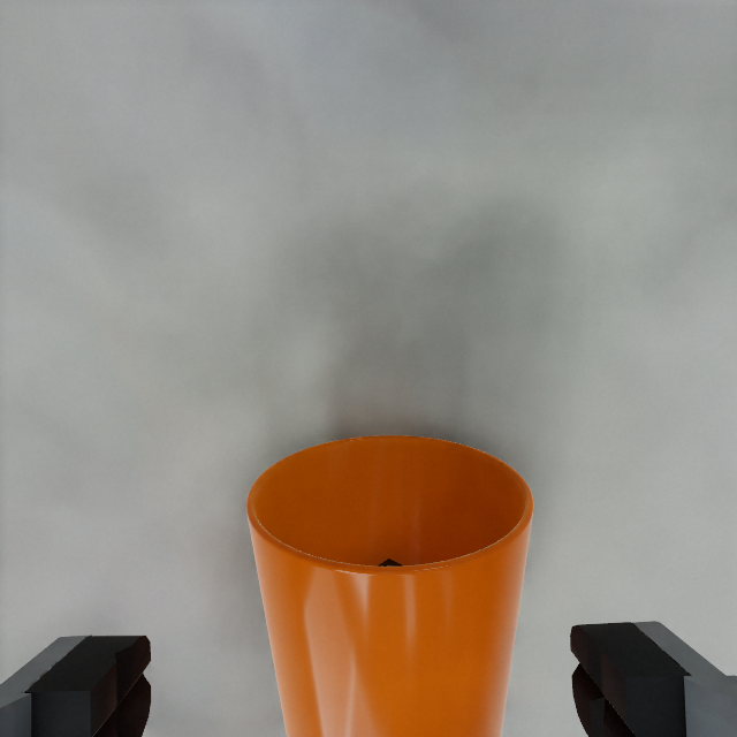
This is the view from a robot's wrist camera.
Which is further into the scene, the orange cup at (427, 675) or the surface at (29, 214)? surface at (29, 214)
From the camera, how far is the surface at (730, 401), in centimetres? 13.6
Find the distance between the surface at (235, 340) and the camera. Measure in centimetres. 13.2
How far is the surface at (514, 226) from me, looking through this camera, in centimetres? 12.9
Less than 20 cm from the camera: is that where the surface at (189, 367) is? Reply YES or NO. YES
Find the distance between the orange cup at (427, 675) and the surface at (730, 401). Measure in centimetres. 12.5
What's the depth of the surface at (136, 643) in this frame, in centimetres? 7.6
i need the depth for the surface at (308, 187)
Measure in centimetres. 12.7
